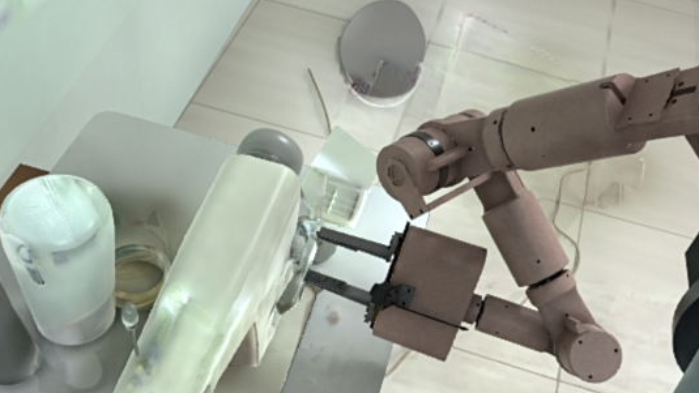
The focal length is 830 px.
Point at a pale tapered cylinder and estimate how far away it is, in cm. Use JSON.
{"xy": [63, 294], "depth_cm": 94.0}
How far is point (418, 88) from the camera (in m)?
2.645
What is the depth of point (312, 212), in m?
1.208
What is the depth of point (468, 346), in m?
2.033
